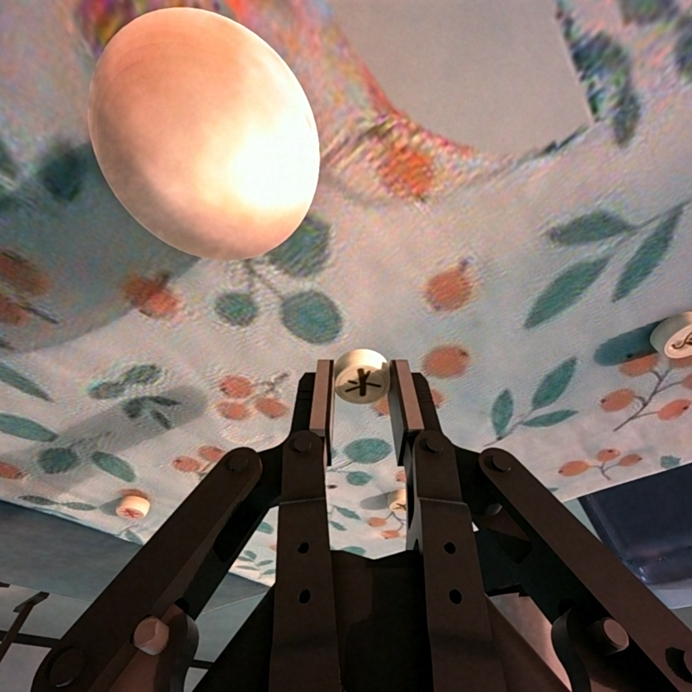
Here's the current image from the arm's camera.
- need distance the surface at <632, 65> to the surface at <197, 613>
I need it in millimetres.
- about 216 millimeters
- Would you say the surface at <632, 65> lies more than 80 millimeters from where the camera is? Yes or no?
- yes
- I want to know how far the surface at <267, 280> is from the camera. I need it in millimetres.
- about 161 millimeters
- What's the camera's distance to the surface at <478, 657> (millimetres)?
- about 58 millimeters
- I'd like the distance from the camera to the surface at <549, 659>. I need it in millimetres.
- about 405 millimeters
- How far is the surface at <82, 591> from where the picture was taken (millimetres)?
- about 461 millimeters
